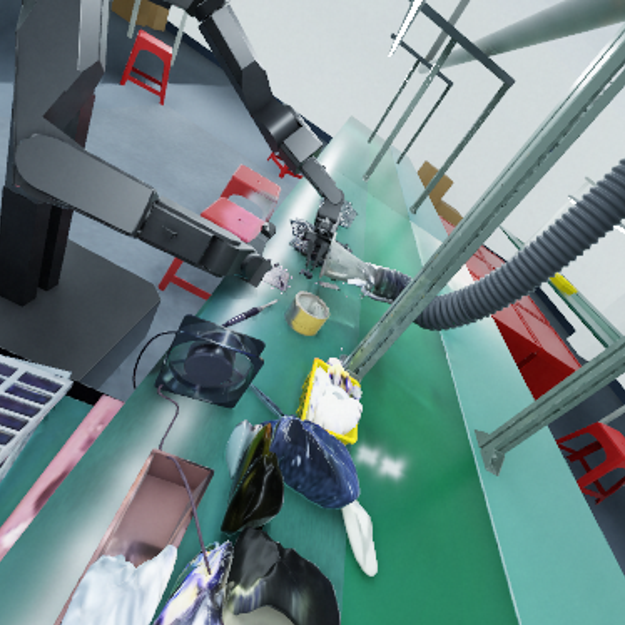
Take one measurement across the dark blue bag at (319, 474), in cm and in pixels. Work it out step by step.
Real span ≈ 15.3 cm
Edges: (292, 414), (335, 509)
Span in the image = √((335 - 292)² + (509 - 414)²) = 104 px
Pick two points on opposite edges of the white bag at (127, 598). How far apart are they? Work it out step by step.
Real span ≈ 6.8 cm
Edges: (82, 579), (155, 610)
Span in the image = √((155 - 82)² + (610 - 579)²) = 79 px
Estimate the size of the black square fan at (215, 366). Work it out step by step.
Real span ≈ 12.9 cm
Edges: (169, 349), (251, 379)
Span in the image = √((251 - 169)² + (379 - 349)²) = 87 px
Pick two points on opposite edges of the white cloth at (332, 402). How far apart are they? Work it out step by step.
Real span ≈ 9.8 cm
Edges: (311, 392), (360, 417)
Span in the image = √((360 - 311)² + (417 - 392)²) = 55 px
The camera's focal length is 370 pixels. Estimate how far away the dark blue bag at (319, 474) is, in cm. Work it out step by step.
Depth = focal length × real span / span in the image = 370 × 15.3 / 104 = 54.4 cm
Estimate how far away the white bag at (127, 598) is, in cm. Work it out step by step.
Depth = focal length × real span / span in the image = 370 × 6.8 / 79 = 31.8 cm
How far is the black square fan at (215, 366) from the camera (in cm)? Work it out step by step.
Depth = focal length × real span / span in the image = 370 × 12.9 / 87 = 54.9 cm
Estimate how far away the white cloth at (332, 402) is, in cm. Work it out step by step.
Depth = focal length × real span / span in the image = 370 × 9.8 / 55 = 65.9 cm
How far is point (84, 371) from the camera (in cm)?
102.5
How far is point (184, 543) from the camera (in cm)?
42.5
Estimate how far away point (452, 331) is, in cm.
137.9
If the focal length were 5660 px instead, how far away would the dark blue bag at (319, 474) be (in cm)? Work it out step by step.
Depth = focal length × real span / span in the image = 5660 × 15.3 / 104 = 832.7 cm
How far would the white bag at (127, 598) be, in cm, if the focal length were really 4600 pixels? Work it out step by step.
Depth = focal length × real span / span in the image = 4600 × 6.8 / 79 = 395.9 cm
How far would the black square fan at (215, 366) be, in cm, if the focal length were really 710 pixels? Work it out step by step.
Depth = focal length × real span / span in the image = 710 × 12.9 / 87 = 105.3 cm
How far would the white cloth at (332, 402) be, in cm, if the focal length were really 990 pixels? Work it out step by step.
Depth = focal length × real span / span in the image = 990 × 9.8 / 55 = 176.4 cm
